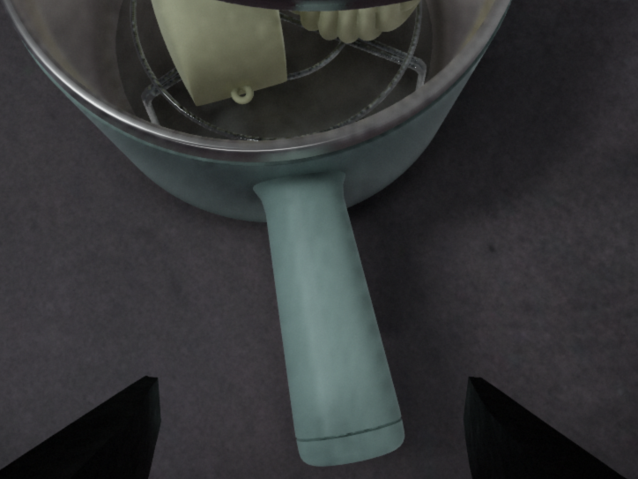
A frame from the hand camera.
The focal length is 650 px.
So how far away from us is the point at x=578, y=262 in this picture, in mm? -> 255 millimeters.
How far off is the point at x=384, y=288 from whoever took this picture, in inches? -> Looks like 10.0 inches.
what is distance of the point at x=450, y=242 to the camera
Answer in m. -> That's 0.256 meters.
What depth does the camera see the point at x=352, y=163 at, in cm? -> It's roughly 19.4 centimeters from the lens.
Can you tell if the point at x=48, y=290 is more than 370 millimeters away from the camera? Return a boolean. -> False
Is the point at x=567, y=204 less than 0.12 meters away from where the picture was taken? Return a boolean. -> False
